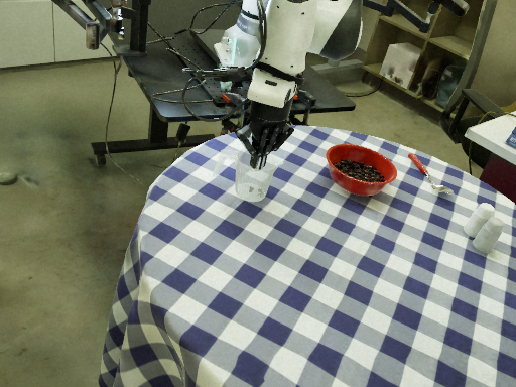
the red bowl vs the clear jug, which is further away
Answer:
red bowl
Does the width of the red bowl exceed 79 mm? Write 1 for yes and 0 for no.
Answer:
1
